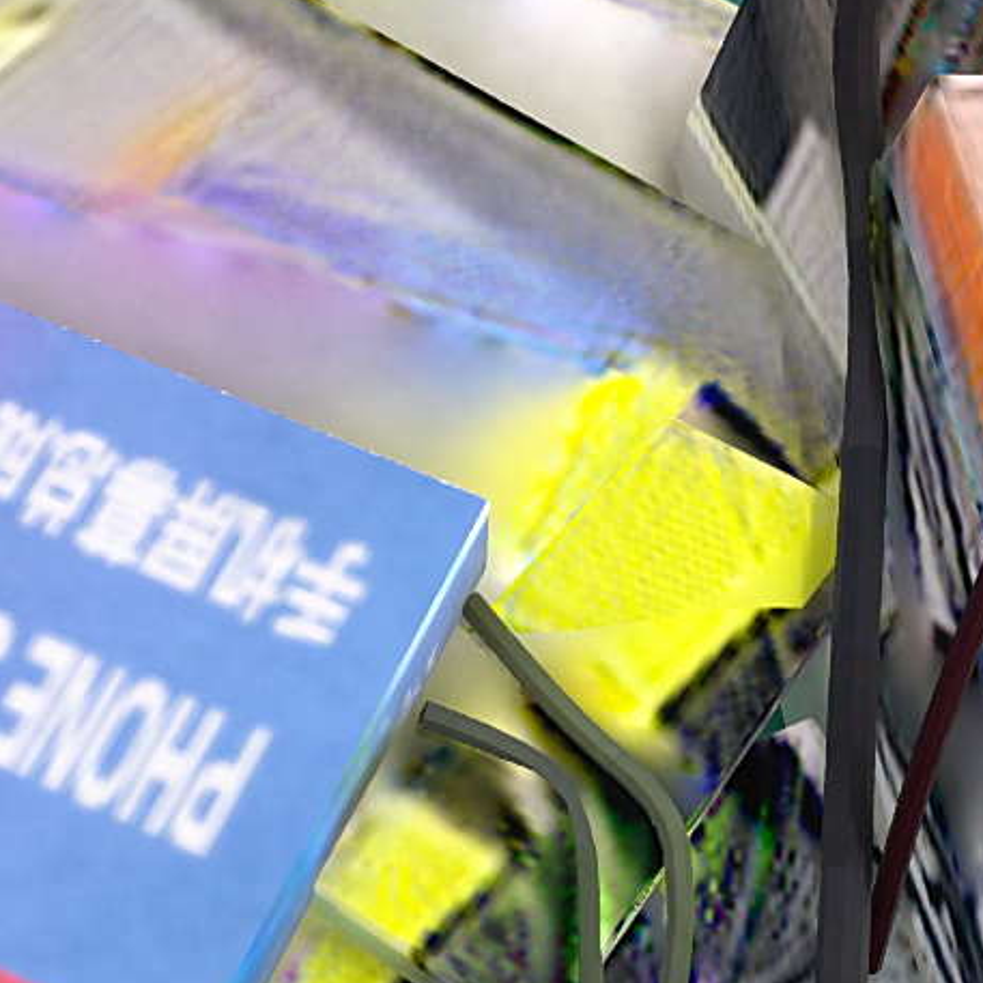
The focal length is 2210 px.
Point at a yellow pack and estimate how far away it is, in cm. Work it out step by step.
Position in the image: (753, 530)
Edges: (652, 435), (671, 616)
Apparent size = sqrt((671 - 652)^2 + (616 - 435)^2) = 182 px
Physical size: about 3.0 cm
Distance from the camera = focal length * physical size / apparent size = 2210 * 3.0 / 182 = 36.4 cm
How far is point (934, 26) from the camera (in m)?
0.366
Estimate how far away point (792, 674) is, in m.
0.349
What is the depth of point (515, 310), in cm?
37.8
